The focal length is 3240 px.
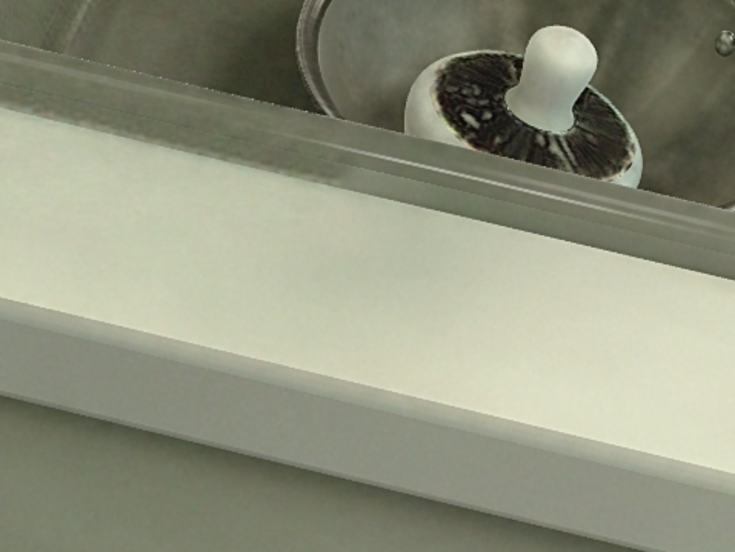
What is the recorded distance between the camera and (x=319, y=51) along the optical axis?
60.4cm

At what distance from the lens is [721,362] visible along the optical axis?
1.624ft

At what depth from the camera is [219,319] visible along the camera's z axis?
48.5cm

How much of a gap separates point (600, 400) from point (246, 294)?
2.20 inches

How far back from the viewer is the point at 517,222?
1.679 ft

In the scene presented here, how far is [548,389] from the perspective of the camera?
0.484 meters

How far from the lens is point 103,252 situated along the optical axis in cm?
49.3

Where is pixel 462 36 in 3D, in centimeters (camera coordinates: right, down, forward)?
(1.9, -4.7, 64.1)

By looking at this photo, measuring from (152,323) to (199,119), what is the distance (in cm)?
4.5

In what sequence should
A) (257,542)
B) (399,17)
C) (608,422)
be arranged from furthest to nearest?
(399,17), (257,542), (608,422)

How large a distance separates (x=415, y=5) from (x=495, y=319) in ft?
0.502

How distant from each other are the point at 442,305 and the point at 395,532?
37 mm

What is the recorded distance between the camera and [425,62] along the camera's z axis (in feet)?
2.088

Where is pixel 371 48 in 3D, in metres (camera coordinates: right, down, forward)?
(0.001, -0.044, 0.628)

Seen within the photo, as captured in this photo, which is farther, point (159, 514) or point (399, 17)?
point (399, 17)

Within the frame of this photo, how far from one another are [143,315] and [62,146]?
41 millimetres

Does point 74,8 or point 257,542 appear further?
point 74,8

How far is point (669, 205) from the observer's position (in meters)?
0.515

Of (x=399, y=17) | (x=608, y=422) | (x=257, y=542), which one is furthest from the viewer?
(x=399, y=17)

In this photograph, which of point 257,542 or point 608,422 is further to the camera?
point 257,542

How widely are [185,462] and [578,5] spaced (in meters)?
0.177

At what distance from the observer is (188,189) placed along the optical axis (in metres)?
0.508

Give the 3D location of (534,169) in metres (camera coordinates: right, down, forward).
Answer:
(0.027, -0.017, 0.516)
